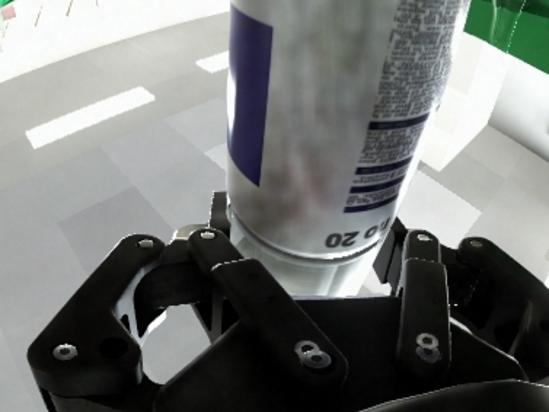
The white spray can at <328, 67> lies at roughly 7.6 cm from the camera.
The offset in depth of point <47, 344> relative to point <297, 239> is -4.2 cm.
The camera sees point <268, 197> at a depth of 10.7 cm.
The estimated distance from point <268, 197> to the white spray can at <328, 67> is 4.1 cm.
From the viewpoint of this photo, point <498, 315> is 10.9 cm away.
